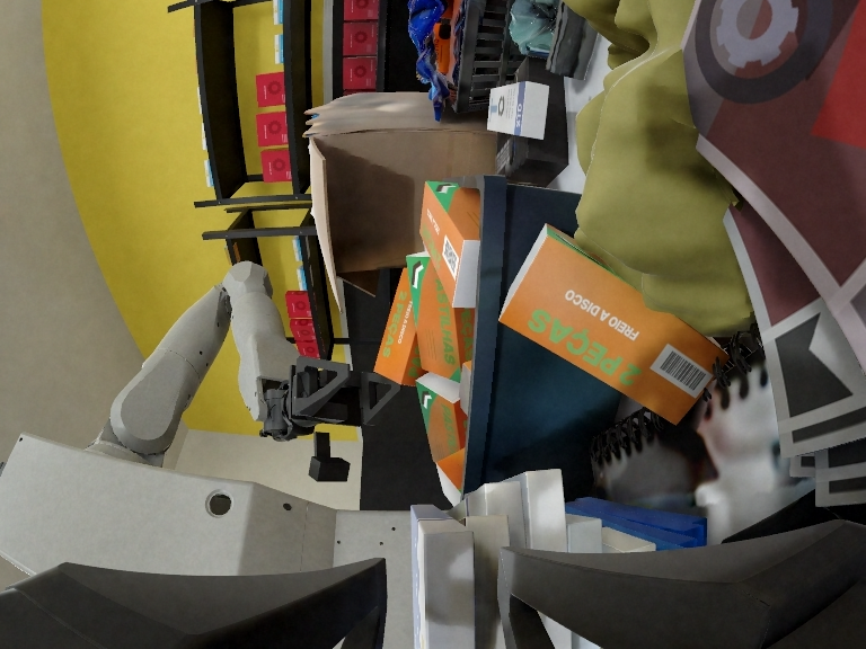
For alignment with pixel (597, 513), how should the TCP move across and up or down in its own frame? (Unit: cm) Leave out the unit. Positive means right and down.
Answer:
(9.2, 3.1)
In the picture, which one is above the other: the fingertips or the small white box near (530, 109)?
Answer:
the small white box near (530, 109)
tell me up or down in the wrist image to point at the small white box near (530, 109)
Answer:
up
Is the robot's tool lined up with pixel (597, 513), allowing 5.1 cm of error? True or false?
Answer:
false
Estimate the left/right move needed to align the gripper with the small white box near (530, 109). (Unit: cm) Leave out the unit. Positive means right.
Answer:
8.0
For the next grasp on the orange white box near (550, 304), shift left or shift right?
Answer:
right
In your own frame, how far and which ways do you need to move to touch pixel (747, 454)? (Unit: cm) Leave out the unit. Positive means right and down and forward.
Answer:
(12.8, -1.3, 3.3)
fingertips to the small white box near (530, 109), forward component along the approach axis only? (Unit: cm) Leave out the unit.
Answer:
16.1
